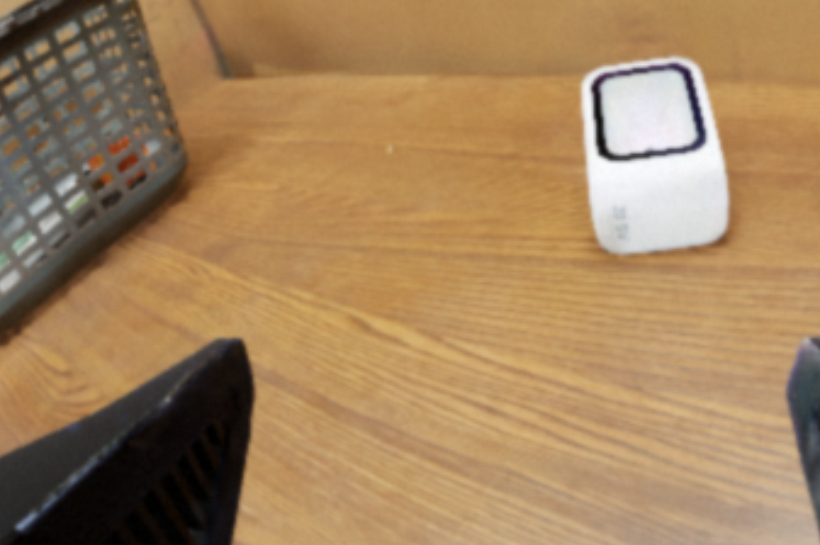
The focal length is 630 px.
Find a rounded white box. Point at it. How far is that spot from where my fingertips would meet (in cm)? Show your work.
Where the fingertips would meet: at (528, 379), depth ≈ 10.4 cm
Rounded white box: at (677, 164), depth ≈ 39.1 cm
Ahead = object depth − fingertip depth = 39.1 − 10.4 = 28.7 cm
Right of the fingertips ≈ 11.4 cm
Down from the fingertips ≈ -4.6 cm
Total distance = √(ahead² + right² + down²) = √(28.7² + 11.4² + (-4.6)²) = 31.2 cm
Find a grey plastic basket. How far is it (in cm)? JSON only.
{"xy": [37, 13], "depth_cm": 46.9}
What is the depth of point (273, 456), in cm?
34.1
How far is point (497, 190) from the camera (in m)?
0.526
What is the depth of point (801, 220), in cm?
40.1
